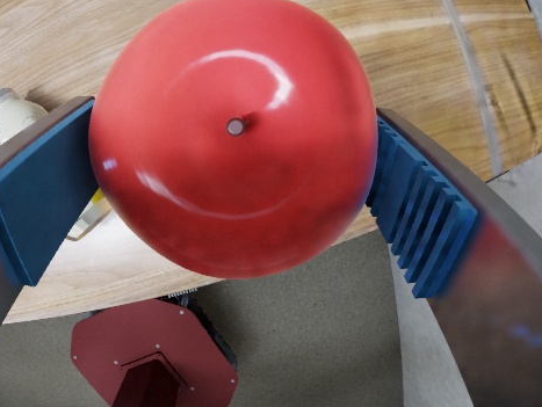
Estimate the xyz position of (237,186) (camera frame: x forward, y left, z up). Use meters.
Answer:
(0.058, 0.006, 0.003)

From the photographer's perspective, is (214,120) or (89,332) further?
(89,332)

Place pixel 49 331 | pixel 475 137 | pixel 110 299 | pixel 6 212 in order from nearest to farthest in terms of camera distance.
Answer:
1. pixel 6 212
2. pixel 110 299
3. pixel 475 137
4. pixel 49 331

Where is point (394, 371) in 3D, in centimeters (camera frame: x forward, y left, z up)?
(144.1, -65.6, -87.9)

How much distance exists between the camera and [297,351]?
4.376 feet

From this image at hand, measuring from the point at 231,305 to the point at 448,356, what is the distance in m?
0.881

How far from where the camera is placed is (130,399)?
28.27 inches

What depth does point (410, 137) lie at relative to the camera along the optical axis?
6.4 cm

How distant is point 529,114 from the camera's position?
0.373m

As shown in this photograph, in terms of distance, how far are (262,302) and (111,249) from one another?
103.0 centimetres

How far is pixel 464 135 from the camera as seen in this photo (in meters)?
0.356

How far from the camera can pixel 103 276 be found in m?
0.318

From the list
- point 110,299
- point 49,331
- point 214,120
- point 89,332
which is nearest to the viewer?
point 214,120

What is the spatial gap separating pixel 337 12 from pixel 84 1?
0.294 meters

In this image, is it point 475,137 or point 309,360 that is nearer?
point 475,137

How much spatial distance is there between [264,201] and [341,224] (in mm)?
19

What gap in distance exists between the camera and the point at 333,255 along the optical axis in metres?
1.286

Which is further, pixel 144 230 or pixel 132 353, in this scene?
pixel 132 353

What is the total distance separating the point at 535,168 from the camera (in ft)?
1.600

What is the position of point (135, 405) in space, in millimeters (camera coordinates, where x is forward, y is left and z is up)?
(685, 340, -550)

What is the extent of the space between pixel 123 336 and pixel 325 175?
1.052 metres

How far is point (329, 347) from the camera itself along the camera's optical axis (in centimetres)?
135.3

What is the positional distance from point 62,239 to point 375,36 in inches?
14.63
